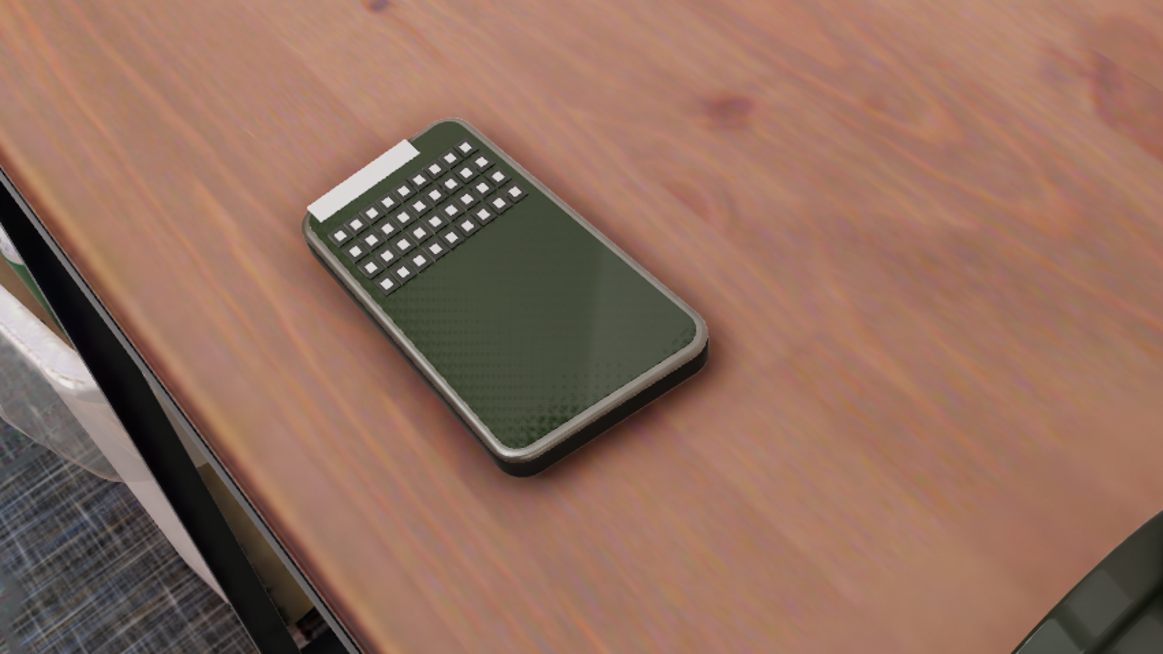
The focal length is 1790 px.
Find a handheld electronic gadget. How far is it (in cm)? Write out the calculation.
Location: (442, 215)
Edge pixels: (412, 368), (584, 218)
Span in the image = sqrt((584 - 412)^2 + (368 - 218)^2) = 228 px
Physical span: about 5.9 cm
Depth = focal length * physical span / span in the image = 1790 * 5.9 / 228 = 46.3 cm
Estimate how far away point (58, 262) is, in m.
0.79
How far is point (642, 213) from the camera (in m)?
0.47
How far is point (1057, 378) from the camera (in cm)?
40.7
